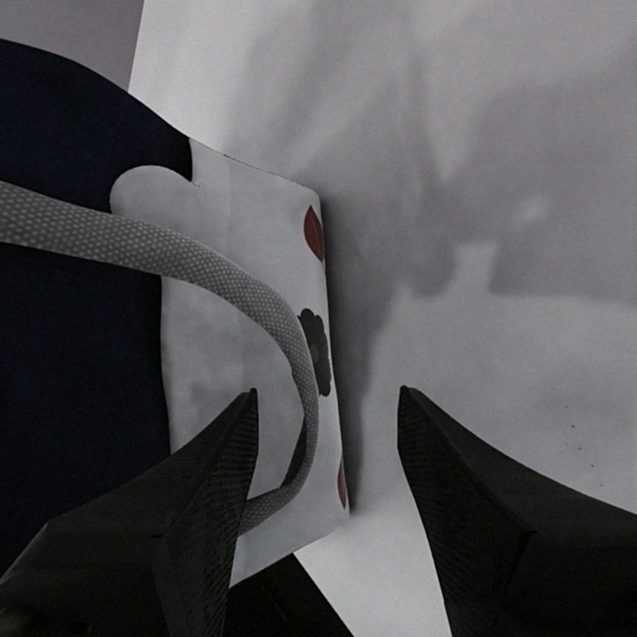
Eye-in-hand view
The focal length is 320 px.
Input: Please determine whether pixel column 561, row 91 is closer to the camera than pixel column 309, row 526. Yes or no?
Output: yes
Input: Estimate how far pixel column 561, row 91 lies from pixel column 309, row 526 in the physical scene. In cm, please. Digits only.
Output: 26.3
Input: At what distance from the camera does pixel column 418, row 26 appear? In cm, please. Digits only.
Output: 19.5
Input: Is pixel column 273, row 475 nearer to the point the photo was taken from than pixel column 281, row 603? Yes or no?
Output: yes
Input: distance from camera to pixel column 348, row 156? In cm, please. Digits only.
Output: 22.6
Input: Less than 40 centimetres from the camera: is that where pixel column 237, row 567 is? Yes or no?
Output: yes
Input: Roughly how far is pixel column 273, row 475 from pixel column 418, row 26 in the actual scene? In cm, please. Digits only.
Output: 28.0
